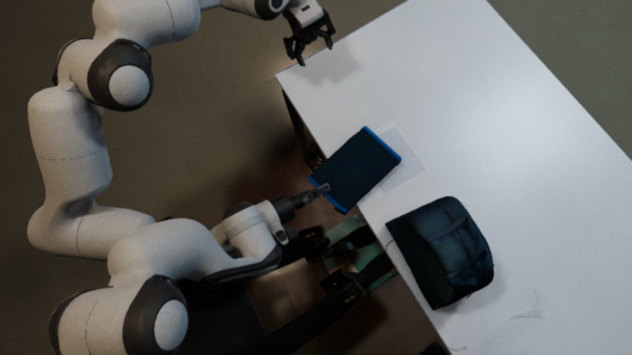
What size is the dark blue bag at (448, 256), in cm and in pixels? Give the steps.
Actual span ≈ 23.5 cm
Edge pixels: (421, 206), (470, 296)
Span in the image = sqrt((470 - 421)^2 + (296 - 206)^2) = 102 px
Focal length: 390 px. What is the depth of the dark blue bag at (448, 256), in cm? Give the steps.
Distance from the camera = focal length * actual span / span in the image = 390 * 23.5 / 102 = 89.9 cm
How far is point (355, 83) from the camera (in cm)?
128.1
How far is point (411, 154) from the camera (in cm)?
119.7
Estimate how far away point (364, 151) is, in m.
1.15
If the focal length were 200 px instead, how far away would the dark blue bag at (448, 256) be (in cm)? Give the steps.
Distance from the camera = focal length * actual span / span in the image = 200 * 23.5 / 102 = 46.1 cm
